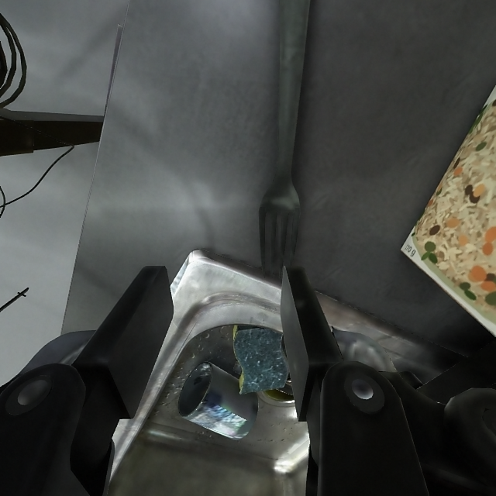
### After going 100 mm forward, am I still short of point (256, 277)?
No

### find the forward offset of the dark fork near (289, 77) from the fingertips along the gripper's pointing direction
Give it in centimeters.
Approximately 5.5 cm.

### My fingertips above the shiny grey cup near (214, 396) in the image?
Yes.

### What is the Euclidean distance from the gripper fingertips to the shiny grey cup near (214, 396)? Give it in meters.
0.305 m in a straight line.

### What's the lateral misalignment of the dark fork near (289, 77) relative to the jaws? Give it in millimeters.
Roughly 26 mm right for the dark fork near (289, 77).

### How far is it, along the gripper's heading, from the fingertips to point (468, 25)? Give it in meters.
Something like 0.063 m.

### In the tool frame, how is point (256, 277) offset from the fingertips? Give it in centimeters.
Measured from the fingertips in the end effector's frame, point (256, 277) lies 1.4 cm right, 3.6 cm down and 5.8 cm forward.

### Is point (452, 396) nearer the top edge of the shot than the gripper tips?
No.

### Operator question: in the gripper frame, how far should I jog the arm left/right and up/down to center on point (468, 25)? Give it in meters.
The alignment correction needed for point (468, 25) in gripper coordinates is 0.101 m right and 0.089 m up.

